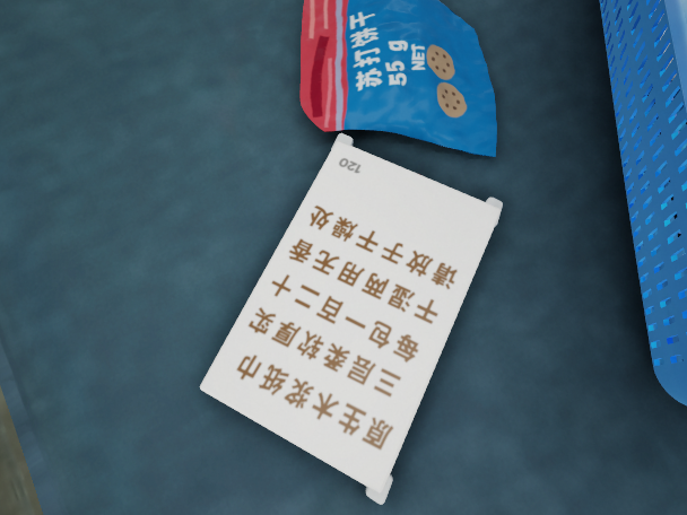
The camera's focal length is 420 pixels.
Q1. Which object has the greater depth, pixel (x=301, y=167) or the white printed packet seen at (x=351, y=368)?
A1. pixel (x=301, y=167)

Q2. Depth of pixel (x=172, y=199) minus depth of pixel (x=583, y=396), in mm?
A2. The gap is 38 mm.

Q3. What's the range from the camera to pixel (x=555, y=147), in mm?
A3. It's roughly 241 mm from the lens.

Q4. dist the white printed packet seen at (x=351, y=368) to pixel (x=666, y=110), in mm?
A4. Estimated: 171 mm.

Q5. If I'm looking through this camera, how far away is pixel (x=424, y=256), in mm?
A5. Somewhere near 209 mm.

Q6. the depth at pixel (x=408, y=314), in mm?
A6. Around 201 mm.

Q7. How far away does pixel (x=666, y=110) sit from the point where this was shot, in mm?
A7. I'd say 174 mm.

